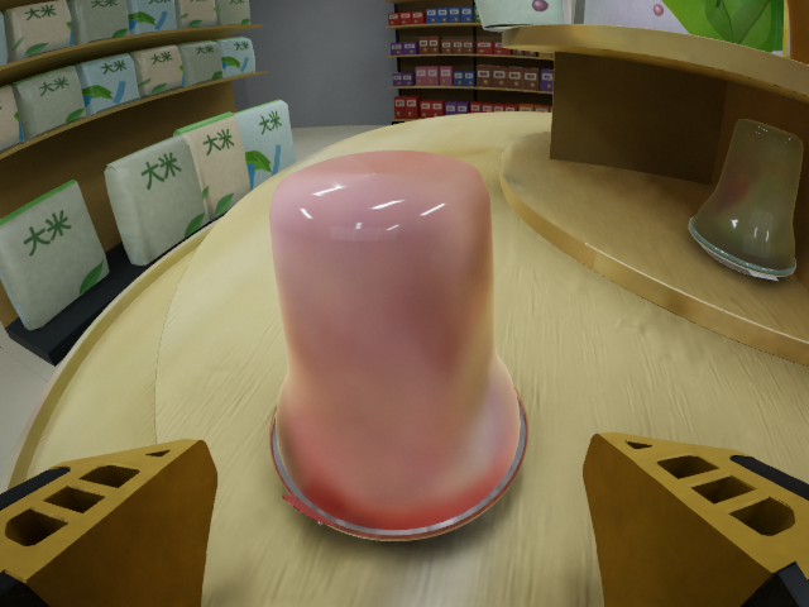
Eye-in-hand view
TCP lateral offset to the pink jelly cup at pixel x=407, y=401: right: 0.002 m
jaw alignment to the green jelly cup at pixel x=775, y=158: right: 0.224 m; up: 0.080 m
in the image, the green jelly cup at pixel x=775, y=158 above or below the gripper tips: above
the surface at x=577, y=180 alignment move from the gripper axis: right: 0.165 m; up: 0.029 m
